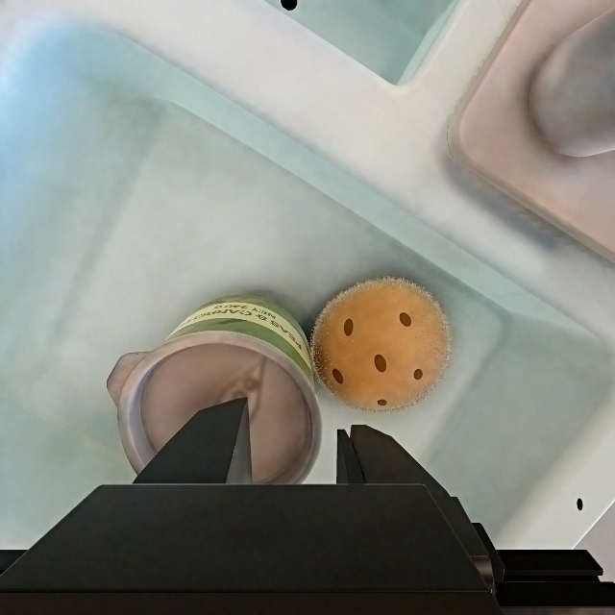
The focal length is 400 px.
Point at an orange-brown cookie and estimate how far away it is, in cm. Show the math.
Position in the image: (386, 327)
Endpoints: (369, 280), (393, 412)
Size in pixels = √((393 - 369)² + (412 - 280)²) = 134 px
Physical size ≈ 5.6 cm
Depth = focal length · physical size / size in pixels = 400 · 5.6 / 134 = 16.7 cm
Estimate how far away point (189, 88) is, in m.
0.12
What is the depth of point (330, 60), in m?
0.11
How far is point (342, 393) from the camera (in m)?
0.16
